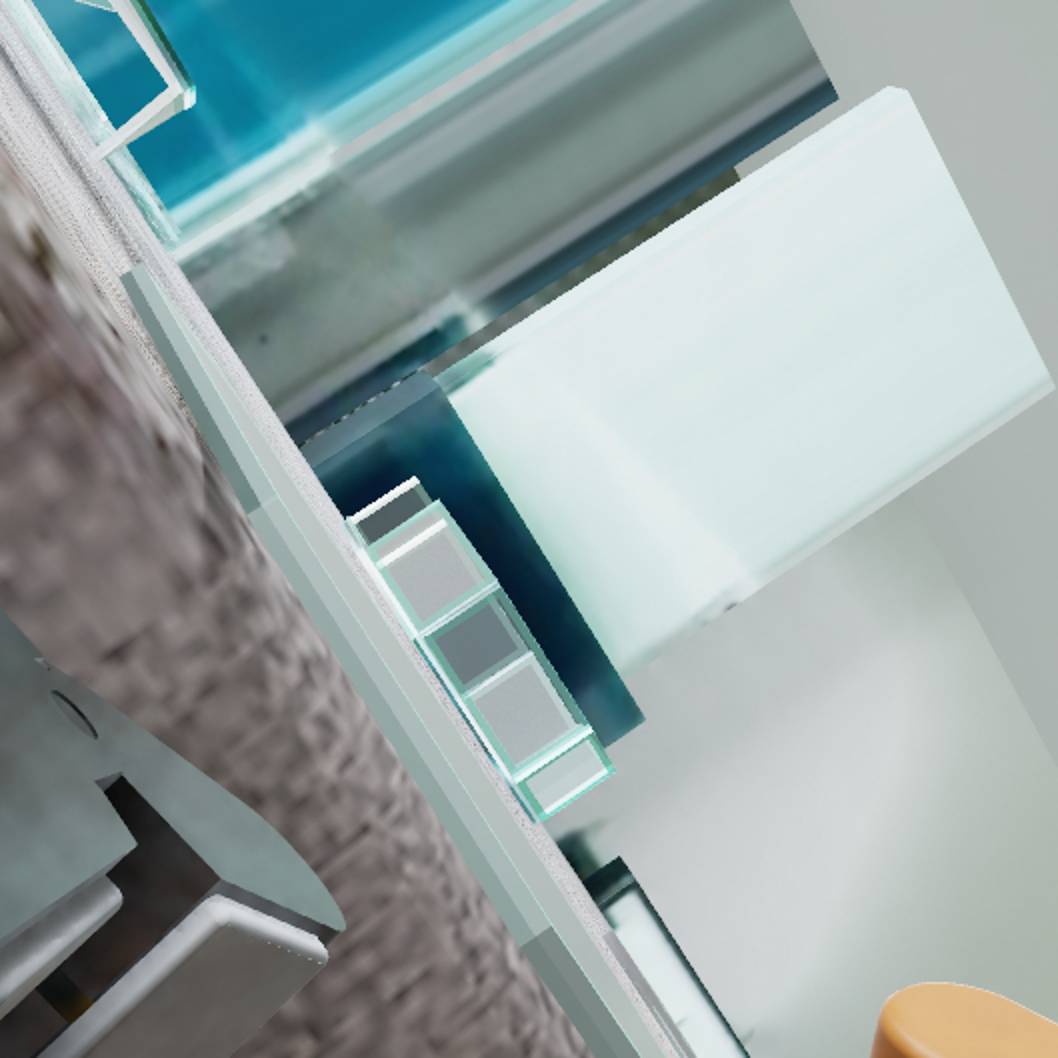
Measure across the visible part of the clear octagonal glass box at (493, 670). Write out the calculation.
Real span ≈ 16.0 cm
Endpoints: (381, 498), (577, 797)
Span in pixels = √((577 - 381)² + (797 - 498)²) = 358 px
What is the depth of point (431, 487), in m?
2.153
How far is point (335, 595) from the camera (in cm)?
20.5
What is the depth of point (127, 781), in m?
0.163
